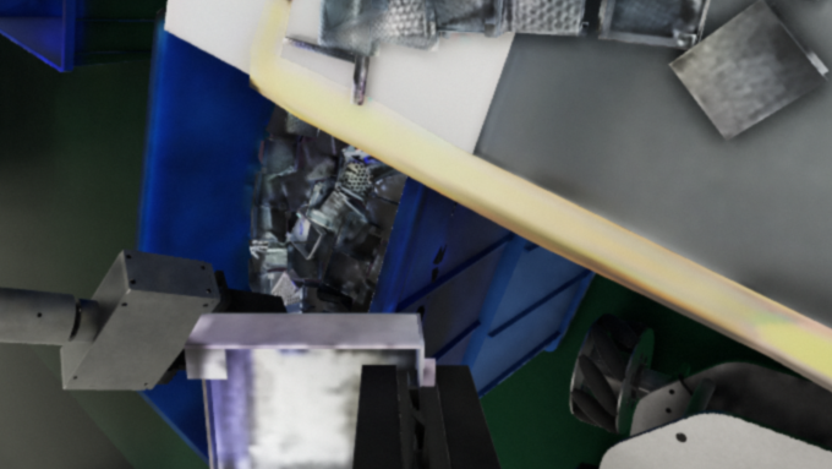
three-part end effector move to the grey square metal plate at (x=755, y=82) (metres; positive means right and up and forward): (+0.153, +0.048, +0.164)
